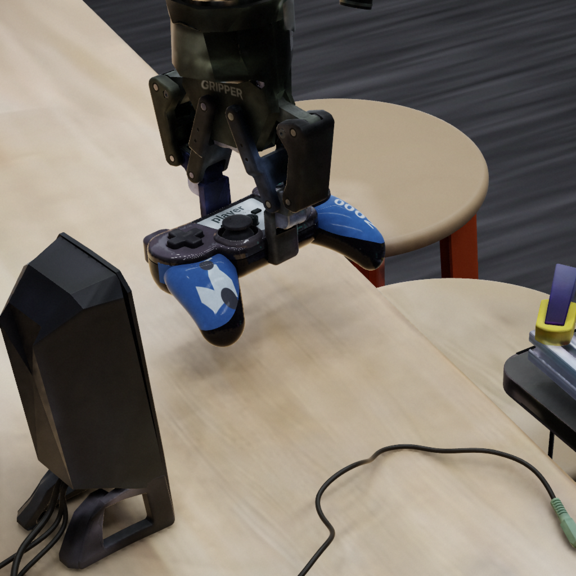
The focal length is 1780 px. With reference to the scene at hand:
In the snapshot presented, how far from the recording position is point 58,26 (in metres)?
1.53

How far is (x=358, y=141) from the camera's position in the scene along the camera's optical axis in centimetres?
198.9

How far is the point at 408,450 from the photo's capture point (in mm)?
1035

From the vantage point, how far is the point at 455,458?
1.03 metres

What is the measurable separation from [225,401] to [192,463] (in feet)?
0.20

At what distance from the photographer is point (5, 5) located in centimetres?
156.3

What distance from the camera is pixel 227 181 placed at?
1.13 metres

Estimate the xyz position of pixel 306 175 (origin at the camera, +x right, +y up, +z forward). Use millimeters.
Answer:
(11, 66, 1042)

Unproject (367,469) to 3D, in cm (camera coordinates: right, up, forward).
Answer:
(4.5, -10.4, 102.2)

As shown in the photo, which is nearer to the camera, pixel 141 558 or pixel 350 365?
pixel 141 558

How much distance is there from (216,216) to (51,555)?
0.26 metres

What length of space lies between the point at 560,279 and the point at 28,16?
0.54 meters

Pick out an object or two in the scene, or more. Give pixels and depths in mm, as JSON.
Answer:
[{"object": "speaker cable", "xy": [55, 488], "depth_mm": 958}, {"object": "aux jack", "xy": [570, 529], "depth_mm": 965}, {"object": "audio cable", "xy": [378, 453], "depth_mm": 1023}]

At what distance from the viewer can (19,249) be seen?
1.23m

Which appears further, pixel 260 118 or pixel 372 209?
pixel 372 209

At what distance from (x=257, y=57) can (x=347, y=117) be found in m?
1.01

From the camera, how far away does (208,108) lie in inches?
42.19

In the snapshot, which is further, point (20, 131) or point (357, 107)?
point (357, 107)
